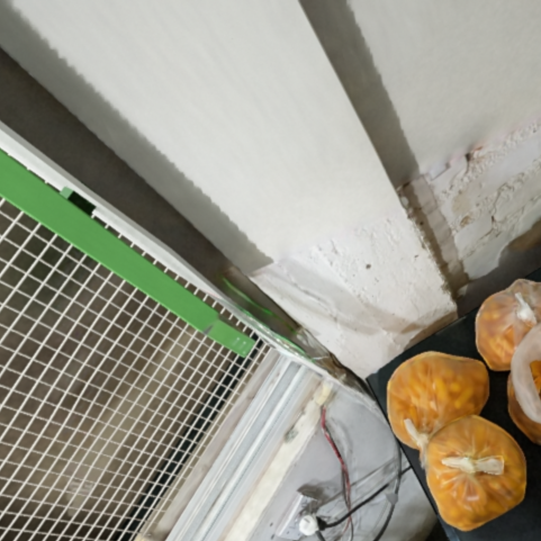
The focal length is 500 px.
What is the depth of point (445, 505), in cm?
71.9
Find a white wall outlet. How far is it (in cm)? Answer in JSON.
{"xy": [297, 517], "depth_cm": 102.5}
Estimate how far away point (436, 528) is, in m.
1.76
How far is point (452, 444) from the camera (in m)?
0.73
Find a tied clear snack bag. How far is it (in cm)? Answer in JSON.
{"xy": [472, 470], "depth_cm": 69.1}
